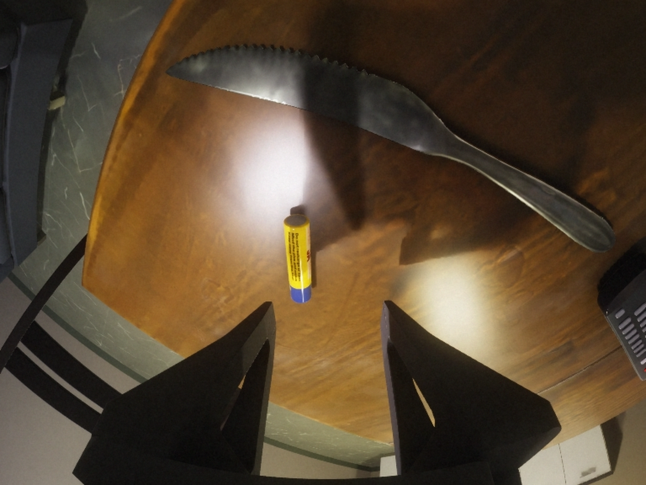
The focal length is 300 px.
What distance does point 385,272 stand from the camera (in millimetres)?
134

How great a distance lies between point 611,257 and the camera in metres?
0.109

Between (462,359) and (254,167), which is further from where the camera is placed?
(254,167)

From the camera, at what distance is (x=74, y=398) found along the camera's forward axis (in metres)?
0.335

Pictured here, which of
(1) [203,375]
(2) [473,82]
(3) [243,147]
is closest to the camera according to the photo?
(1) [203,375]

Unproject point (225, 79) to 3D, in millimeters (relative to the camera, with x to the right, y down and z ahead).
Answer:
(-33, -56, 89)

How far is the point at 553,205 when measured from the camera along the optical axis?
0.314 feet

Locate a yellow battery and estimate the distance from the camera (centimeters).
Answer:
[295,251], 11.9 centimeters

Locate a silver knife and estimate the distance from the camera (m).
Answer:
[259,80], 0.088 m

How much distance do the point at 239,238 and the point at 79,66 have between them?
1270 mm

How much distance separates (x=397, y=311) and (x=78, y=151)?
1.459 meters

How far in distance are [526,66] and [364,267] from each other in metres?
0.106

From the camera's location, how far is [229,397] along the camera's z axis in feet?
0.203

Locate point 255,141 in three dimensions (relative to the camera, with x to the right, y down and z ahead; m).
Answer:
(-0.025, -0.037, 0.104)

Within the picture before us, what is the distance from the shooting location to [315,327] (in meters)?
0.165

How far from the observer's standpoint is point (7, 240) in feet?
2.986

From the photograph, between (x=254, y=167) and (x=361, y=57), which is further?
(x=254, y=167)

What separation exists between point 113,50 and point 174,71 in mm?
1095

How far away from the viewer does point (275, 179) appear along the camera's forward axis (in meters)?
0.113
